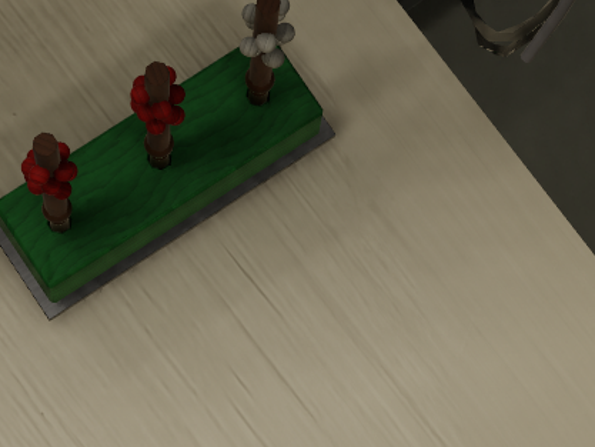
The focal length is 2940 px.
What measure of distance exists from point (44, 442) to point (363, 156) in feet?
0.682

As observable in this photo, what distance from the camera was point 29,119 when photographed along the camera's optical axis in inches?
56.40

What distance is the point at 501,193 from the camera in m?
1.434

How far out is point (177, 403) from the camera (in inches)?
55.35

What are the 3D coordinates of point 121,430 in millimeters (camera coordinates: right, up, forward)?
(-84, -99, 1402)

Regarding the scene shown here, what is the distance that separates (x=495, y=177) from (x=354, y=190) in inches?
2.74

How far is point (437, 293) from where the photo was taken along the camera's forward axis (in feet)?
4.666

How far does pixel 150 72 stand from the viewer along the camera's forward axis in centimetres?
123.7

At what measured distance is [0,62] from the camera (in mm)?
1438

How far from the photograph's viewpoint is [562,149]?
2.204 meters

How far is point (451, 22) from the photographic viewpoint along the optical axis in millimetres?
2222

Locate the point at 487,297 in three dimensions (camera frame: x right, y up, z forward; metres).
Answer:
(0.092, -0.036, 1.423)
